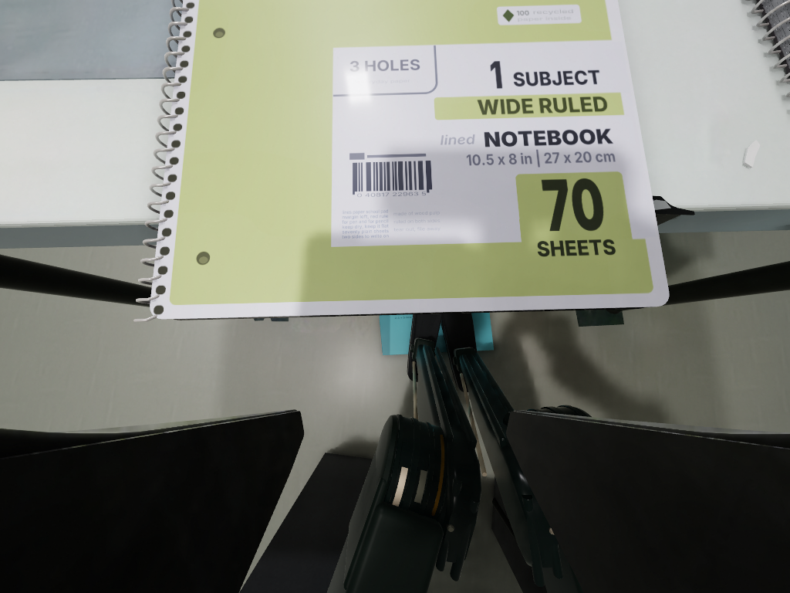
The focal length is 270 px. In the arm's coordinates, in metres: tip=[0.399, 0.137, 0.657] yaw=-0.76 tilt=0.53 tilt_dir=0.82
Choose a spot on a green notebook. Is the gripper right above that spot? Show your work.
Green notebook: at (538, 159)
Going straight down, the gripper lands at: (397, 346)
Error right in the picture ≈ 0.057 m
Error up in the picture ≈ 0.104 m
Picture right, in the arm's axes = (cos(yaw), sin(yaw)) = (cos(-0.76), sin(-0.76)) = (0.725, -0.689)
Picture up, in the arm's axes = (-sin(yaw), cos(yaw)) = (0.689, 0.725)
Move = error right × picture right + error up × picture up = 0.057 × (0.725, -0.689) + 0.104 × (0.689, 0.725) = (0.113, 0.036) m
Goal = tip + move = (0.399, 0.137) + (0.113, 0.036) = (0.512, 0.173) m
Length of the move = √(0.113² + 0.036²) = 0.119 m
Lined up (within 0.02 m)? 0.119 ≥ 0.02, so no
